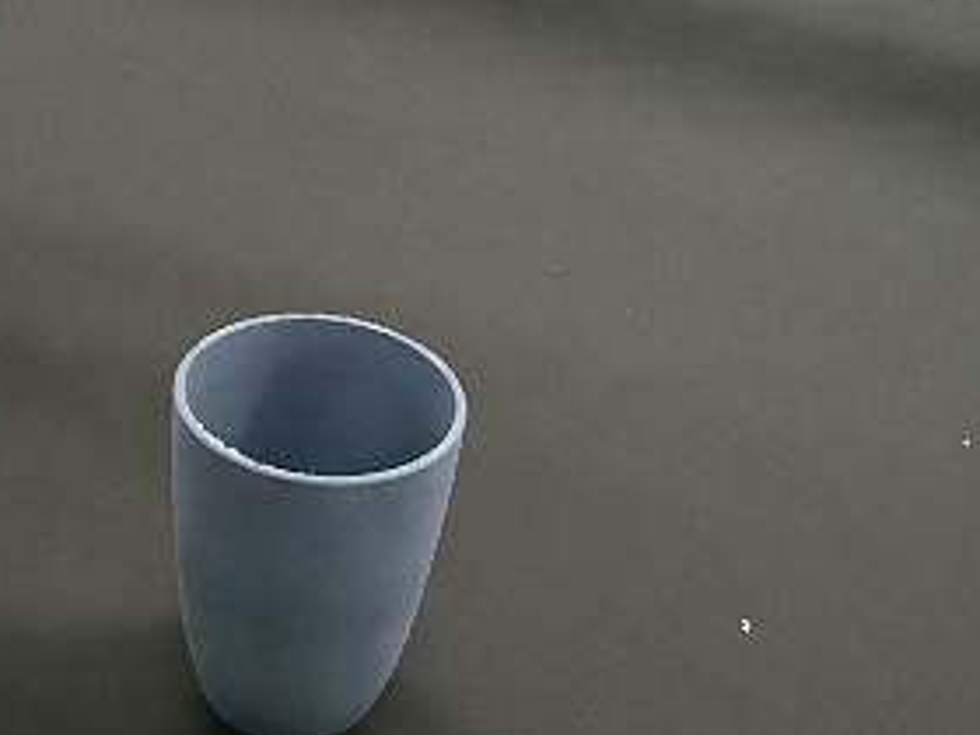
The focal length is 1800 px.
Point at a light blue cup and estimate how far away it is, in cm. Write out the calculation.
Pixel: (278, 593)
Opposite edges: (175, 528), (441, 528)
Apparent size = 441 - 175 = 266 px
Real size ≈ 7.0 cm
Depth = focal length * real size / apparent size = 1800 * 7.0 / 266 = 47.4 cm
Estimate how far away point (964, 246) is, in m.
0.84
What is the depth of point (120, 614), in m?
0.55
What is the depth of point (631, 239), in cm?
79.3
